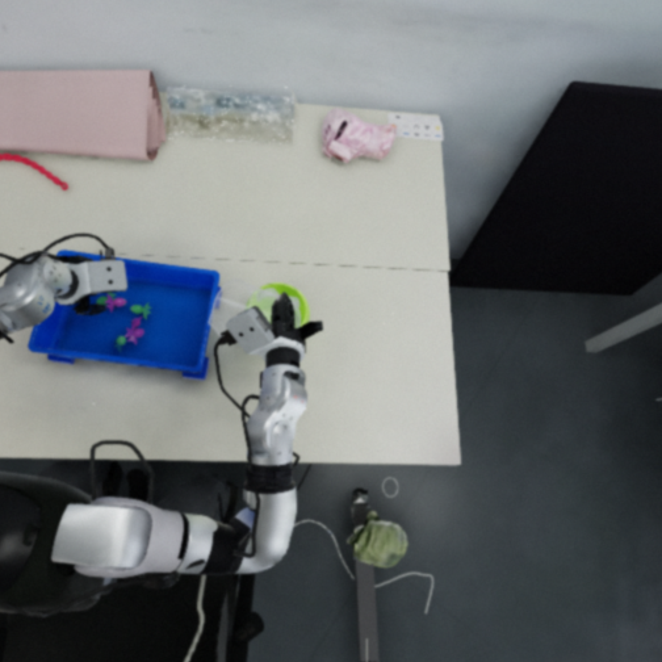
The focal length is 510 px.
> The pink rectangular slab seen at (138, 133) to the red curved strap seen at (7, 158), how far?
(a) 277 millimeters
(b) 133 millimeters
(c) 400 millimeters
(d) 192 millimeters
a
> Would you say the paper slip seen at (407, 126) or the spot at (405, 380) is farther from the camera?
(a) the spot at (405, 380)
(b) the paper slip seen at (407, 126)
b
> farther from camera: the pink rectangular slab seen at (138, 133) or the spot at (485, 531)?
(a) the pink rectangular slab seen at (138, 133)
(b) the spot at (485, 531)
b
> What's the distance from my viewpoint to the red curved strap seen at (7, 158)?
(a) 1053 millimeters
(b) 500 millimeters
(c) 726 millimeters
a
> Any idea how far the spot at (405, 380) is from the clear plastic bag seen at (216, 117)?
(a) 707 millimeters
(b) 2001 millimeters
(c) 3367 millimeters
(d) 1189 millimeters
a
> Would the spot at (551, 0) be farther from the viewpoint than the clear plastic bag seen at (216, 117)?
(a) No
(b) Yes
a
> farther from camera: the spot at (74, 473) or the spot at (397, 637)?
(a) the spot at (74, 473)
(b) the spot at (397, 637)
b
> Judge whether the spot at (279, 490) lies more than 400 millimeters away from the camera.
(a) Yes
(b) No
a
